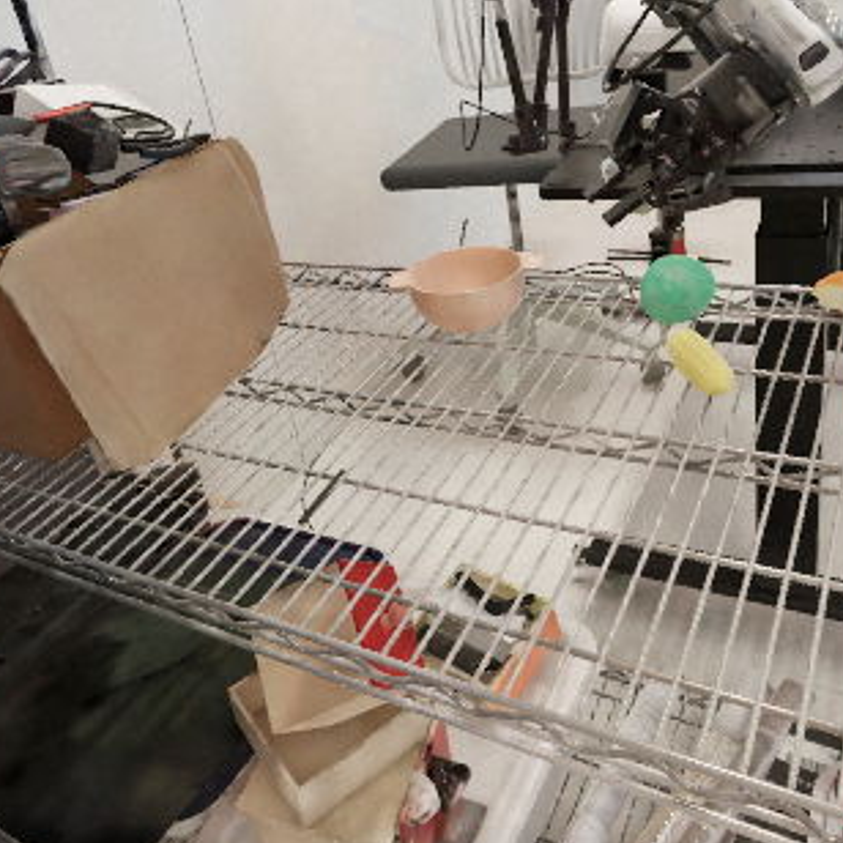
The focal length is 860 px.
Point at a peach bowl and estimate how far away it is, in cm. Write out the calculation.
Position in the image: (491, 275)
Edge pixels: (392, 290), (522, 290)
Apparent size = 522 - 392 = 130 px
True size ~ 13.0 cm
Depth = focal length * true size / apparent size = 860 * 13.0 / 130 = 86.0 cm
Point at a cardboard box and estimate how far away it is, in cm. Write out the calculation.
Position in the image: (34, 376)
Edge pixels: (51, 221), (129, 467)
Apparent size = sqrt((129 - 51)**2 + (467 - 221)**2) = 258 px
True size ~ 22.6 cm
Depth = focal length * true size / apparent size = 860 * 22.6 / 258 = 75.3 cm
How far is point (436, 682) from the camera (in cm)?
48.6
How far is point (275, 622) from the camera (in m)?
0.550
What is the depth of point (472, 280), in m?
0.930
